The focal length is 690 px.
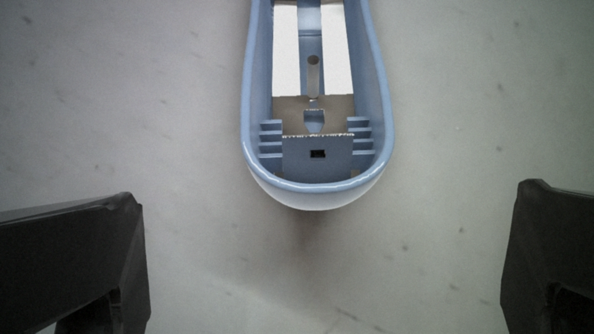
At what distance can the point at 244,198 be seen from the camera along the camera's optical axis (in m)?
0.156

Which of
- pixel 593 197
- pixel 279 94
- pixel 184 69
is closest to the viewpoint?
pixel 593 197

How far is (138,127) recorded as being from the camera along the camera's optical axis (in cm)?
15.7

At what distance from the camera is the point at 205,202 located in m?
0.156

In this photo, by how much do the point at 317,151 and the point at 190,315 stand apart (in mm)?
56

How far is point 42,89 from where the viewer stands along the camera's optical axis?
6.21 inches

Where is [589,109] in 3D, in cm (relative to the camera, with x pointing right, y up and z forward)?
(6.7, 1.3, 15.8)

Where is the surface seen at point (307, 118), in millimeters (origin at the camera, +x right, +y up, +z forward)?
(2, 10, 140)

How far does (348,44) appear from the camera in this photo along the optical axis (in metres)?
0.148

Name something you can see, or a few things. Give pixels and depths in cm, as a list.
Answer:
- blue stapler [322, 108]: 13.6 cm

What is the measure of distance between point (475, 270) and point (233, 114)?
0.213ft

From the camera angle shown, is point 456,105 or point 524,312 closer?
point 524,312

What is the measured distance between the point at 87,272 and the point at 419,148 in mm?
104

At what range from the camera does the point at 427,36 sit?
6.25 inches

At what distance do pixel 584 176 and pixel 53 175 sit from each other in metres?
0.120

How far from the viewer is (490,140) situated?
0.517ft

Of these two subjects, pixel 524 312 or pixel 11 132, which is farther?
pixel 11 132

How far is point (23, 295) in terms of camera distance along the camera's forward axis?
2.08 inches
